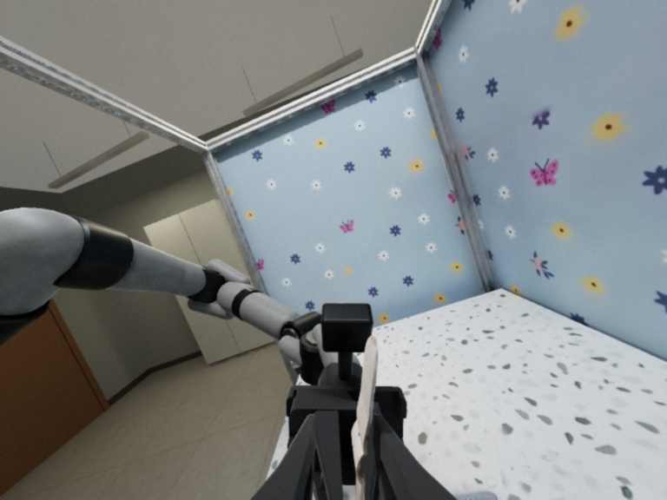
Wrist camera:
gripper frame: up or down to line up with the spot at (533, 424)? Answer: Down
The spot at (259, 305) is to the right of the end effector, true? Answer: Nope
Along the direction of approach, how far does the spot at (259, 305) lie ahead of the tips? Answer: Roughly 296 millimetres
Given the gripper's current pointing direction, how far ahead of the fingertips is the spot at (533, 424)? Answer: Roughly 209 millimetres
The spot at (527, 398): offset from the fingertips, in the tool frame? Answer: 317 millimetres right, then 200 millimetres down, then 249 millimetres forward
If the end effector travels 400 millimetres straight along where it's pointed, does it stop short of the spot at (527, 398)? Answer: Nope
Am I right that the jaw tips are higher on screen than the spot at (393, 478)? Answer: Yep
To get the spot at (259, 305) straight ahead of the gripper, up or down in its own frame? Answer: Down
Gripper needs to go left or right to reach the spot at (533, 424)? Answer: Right
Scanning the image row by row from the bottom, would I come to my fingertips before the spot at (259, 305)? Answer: Yep
